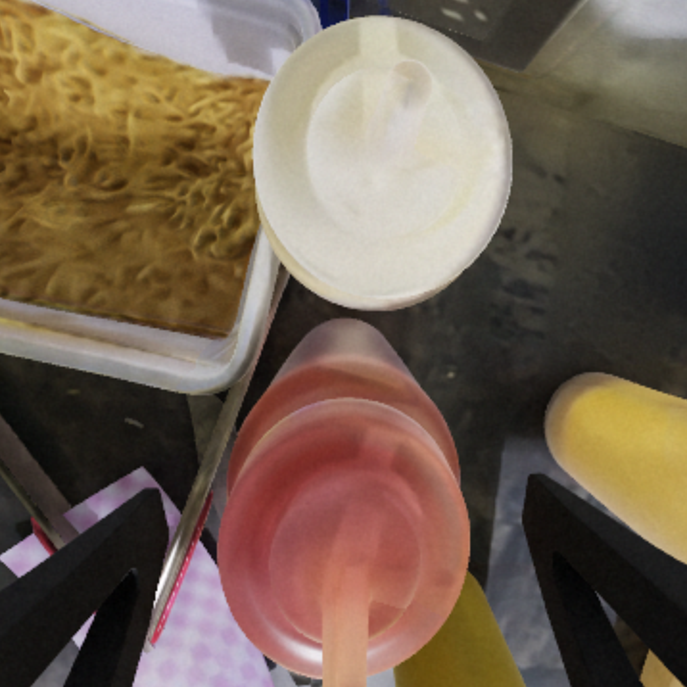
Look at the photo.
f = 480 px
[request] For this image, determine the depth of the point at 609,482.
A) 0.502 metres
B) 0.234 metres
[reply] B
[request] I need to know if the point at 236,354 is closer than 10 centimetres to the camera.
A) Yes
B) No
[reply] B
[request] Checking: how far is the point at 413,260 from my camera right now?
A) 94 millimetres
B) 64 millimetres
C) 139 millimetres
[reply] A
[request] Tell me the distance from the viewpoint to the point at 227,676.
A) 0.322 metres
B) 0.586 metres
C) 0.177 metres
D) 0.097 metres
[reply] A
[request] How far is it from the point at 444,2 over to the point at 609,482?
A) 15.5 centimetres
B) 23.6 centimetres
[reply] B
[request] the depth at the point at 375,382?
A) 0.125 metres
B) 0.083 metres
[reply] A
